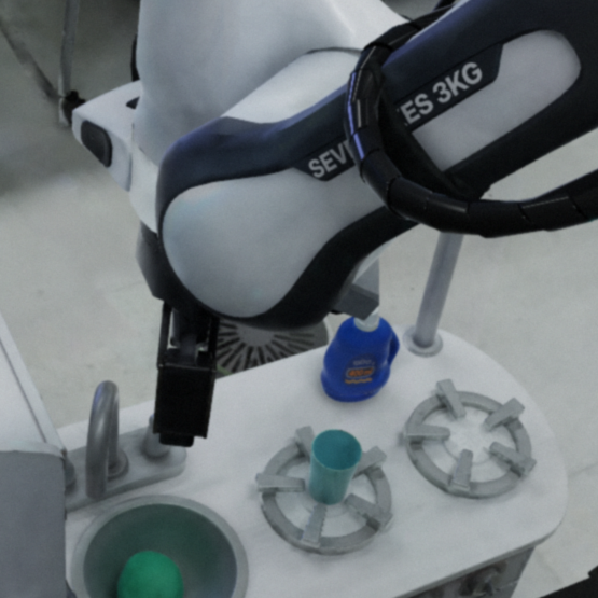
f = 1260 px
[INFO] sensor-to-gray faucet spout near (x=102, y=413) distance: 1087 millimeters
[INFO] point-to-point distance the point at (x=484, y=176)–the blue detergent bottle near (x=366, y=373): 854 millimeters
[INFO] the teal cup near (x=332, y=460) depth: 1242 millimeters
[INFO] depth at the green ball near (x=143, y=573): 1174 millimeters
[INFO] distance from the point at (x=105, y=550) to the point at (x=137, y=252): 550 millimeters
